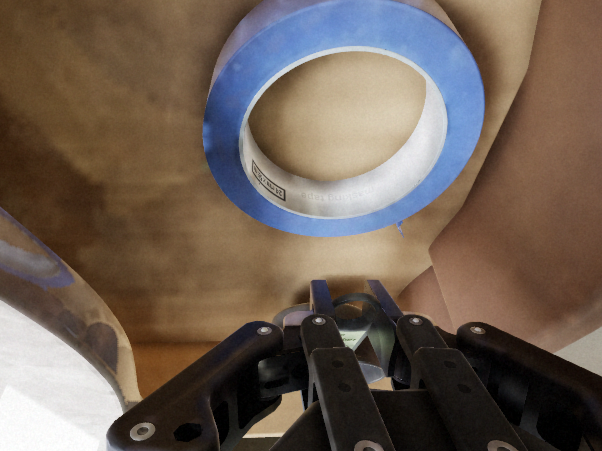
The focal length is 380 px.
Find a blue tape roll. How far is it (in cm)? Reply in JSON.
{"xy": [301, 202], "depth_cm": 18.1}
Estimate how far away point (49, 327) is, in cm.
9.2
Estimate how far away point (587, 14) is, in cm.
11.4
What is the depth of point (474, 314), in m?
0.19
